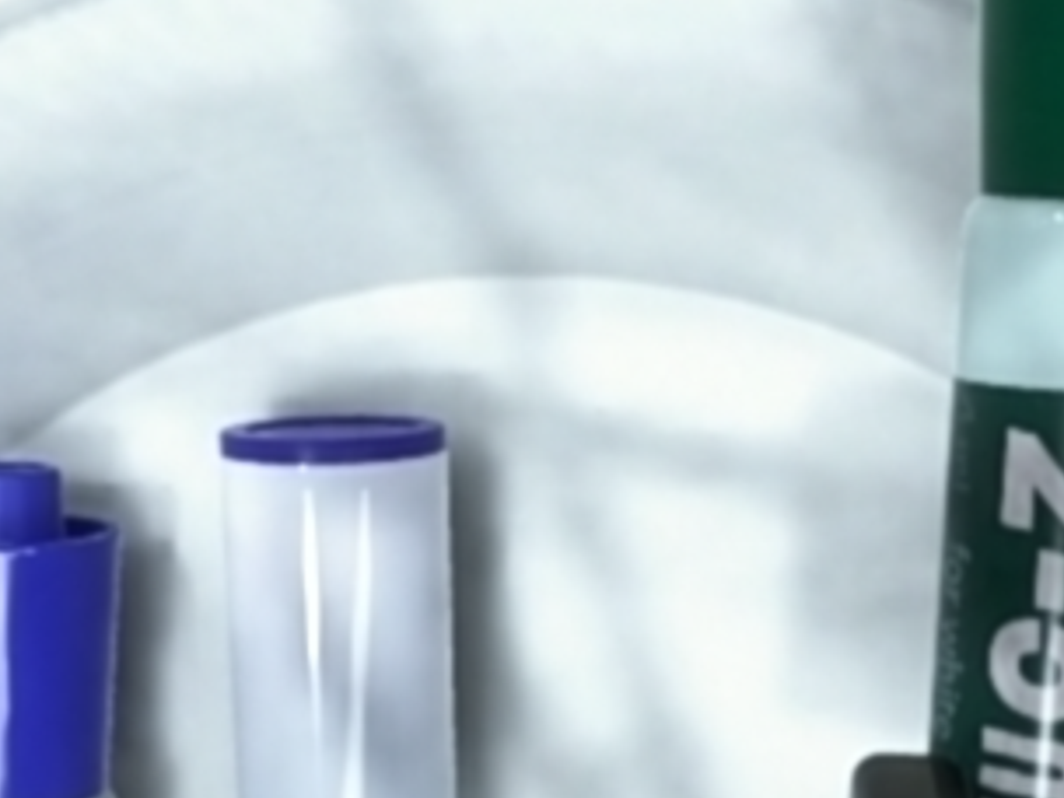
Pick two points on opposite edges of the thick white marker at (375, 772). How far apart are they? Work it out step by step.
Actual size ≈ 1.8 cm
Endpoints: (235, 780), (454, 769)
Apparent size = √((454 − 235)² + (780 − 769)²) = 219 px
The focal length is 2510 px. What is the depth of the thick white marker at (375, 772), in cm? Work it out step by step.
Depth = focal length × actual size / apparent size = 2510 × 1.8 / 219 = 20.6 cm
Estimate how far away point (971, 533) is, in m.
0.164
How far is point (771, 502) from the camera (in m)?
0.218
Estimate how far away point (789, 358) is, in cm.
21.6
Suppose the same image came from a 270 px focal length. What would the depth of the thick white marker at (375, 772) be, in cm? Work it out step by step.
Depth = focal length × actual size / apparent size = 270 × 1.8 / 219 = 2.2 cm
